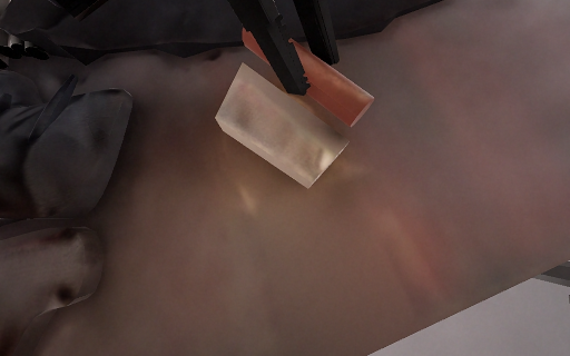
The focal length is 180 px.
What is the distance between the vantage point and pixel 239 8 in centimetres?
8.3

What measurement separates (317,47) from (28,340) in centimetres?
26.3

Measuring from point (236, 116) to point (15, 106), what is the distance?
196 millimetres

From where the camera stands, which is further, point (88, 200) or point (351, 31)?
point (351, 31)

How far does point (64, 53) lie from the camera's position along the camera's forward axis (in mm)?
176

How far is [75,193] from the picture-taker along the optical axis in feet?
0.419

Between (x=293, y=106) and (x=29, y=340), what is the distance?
233mm

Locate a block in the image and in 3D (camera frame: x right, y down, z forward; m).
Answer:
(261, 109), at (-0.016, -0.045, 0.120)

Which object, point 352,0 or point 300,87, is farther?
point 352,0

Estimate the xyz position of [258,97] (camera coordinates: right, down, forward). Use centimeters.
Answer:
(-1.8, -5.4, 12.3)

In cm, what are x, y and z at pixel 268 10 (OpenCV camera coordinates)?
(-0.7, -6.9, 7.5)

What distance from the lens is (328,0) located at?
173 millimetres

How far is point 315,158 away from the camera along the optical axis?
11.1 centimetres

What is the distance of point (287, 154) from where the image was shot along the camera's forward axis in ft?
0.367

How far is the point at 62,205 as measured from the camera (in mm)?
124

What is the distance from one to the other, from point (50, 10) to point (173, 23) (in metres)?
0.110

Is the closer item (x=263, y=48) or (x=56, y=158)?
(x=263, y=48)

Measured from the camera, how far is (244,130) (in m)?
0.116
